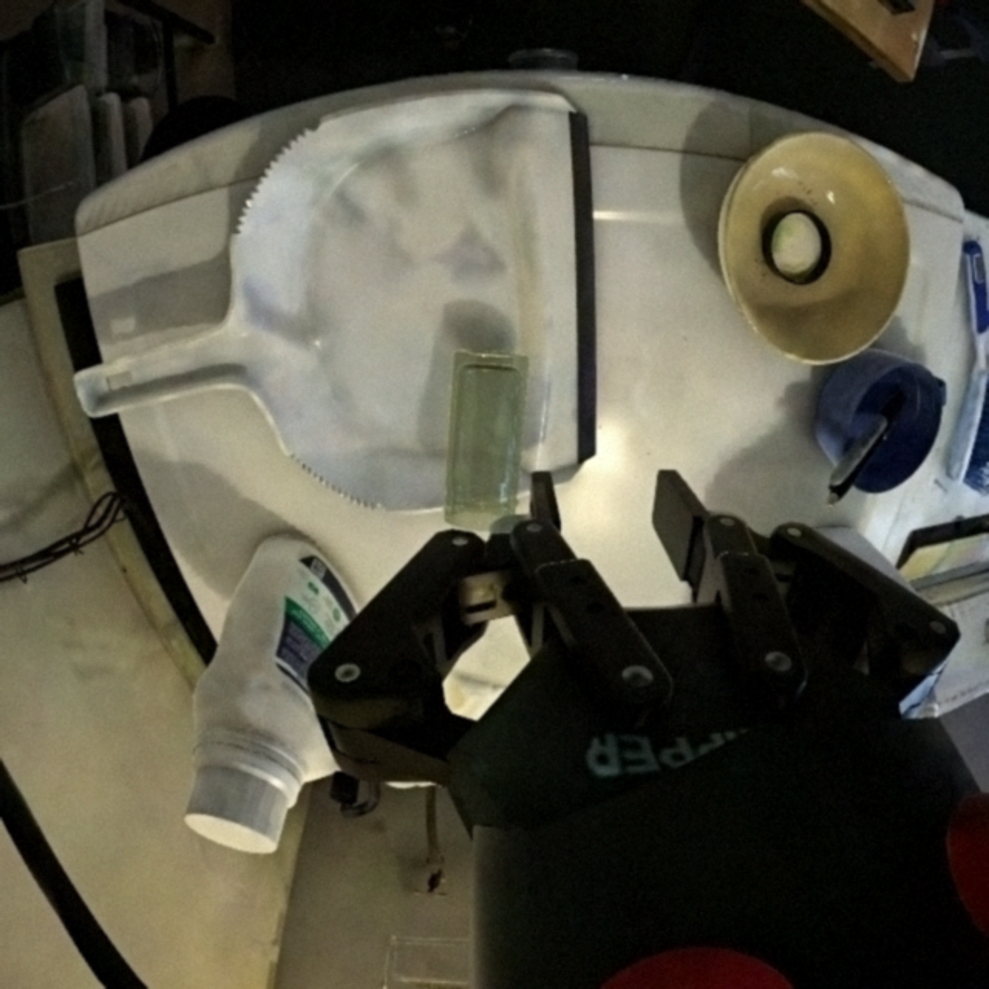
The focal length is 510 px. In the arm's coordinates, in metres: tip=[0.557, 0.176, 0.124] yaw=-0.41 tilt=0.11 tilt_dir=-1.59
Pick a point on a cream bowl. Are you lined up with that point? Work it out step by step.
Cream bowl: at (813, 164)
Going straight down, the gripper lands at: (547, 362)
Gap right in the image ≈ 0.169 m
Gap up in the image ≈ 0.142 m
Image right, in the arm's axes = (cos(yaw), sin(yaw)) = (cos(-0.41), sin(-0.41)) = (0.917, -0.399)
Image up, in the arm's axes = (-sin(yaw), cos(yaw)) = (0.399, 0.917)
Move = gap right × image right + gap up × image up = 0.169 × (0.917, -0.399) + 0.142 × (0.399, 0.917) = (0.212, 0.063) m
New position = tip + move = (0.557, 0.176) + (0.212, 0.063) = (0.769, 0.239) m
Distance to move = √(0.212² + 0.063²) = 0.221 m
Lined up (within 0.02 m)? 0.221 ≥ 0.02, so no
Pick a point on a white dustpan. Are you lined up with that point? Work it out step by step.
White dustpan: at (394, 209)
Going straight down, the gripper lands at: (547, 362)
Gap right in the image ≈ -0.087 m
Gap up in the image ≈ 0.097 m
Image right, in the arm's axes = (cos(yaw), sin(yaw)) = (cos(-0.41), sin(-0.41)) = (0.917, -0.399)
Image up, in the arm's axes = (-sin(yaw), cos(yaw)) = (0.399, 0.917)
Move = gap right × image right + gap up × image up = -0.087 × (0.917, -0.399) + 0.097 × (0.399, 0.917) = (-0.041, 0.124) m
New position = tip + move = (0.557, 0.176) + (-0.041, 0.124) = (0.516, 0.300) m
Distance to move = √((-0.041)² + 0.124²) = 0.131 m
Lined up (within 0.02 m)? 0.131 ≥ 0.02, so no
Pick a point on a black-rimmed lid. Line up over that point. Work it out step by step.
Black-rimmed lid: at (790, 237)
Going straight down, the gripper lands at: (547, 362)
Gap right in the image ≈ 0.160 m
Gap up in the image ≈ 0.090 m
Image right, in the arm's axes = (cos(yaw), sin(yaw)) = (cos(-0.41), sin(-0.41)) = (0.917, -0.399)
Image up, in the arm's axes = (-sin(yaw), cos(yaw)) = (0.399, 0.917)
Move = gap right × image right + gap up × image up = 0.160 × (0.917, -0.399) + 0.090 × (0.399, 0.917) = (0.183, 0.019) m
New position = tip + move = (0.557, 0.176) + (0.183, 0.019) = (0.740, 0.195) m
Distance to move = √(0.183² + 0.019²) = 0.184 m
Lined up before moving (within 0.02 m)? 0.184 ≥ 0.02, so no
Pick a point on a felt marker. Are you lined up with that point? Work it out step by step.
Felt marker: at (876, 430)
Going straight down, the gripper lands at: (547, 362)
Gap right in the image ≈ 0.245 m
Gap up in the image ≈ -0.032 m
Image right, in the arm's axes = (cos(yaw), sin(yaw)) = (cos(-0.41), sin(-0.41)) = (0.917, -0.399)
Image up, in the arm's axes = (-sin(yaw), cos(yaw)) = (0.399, 0.917)
Move = gap right × image right + gap up × image up = 0.245 × (0.917, -0.399) + (-0.032) × (0.399, 0.917) = (0.212, -0.127) m
New position = tip + move = (0.557, 0.176) + (0.212, -0.127) = (0.769, 0.049) m
Distance to move = √(0.212² + (-0.127)²) = 0.247 m
Lined up (within 0.02 m)? 0.247 ≥ 0.02, so no
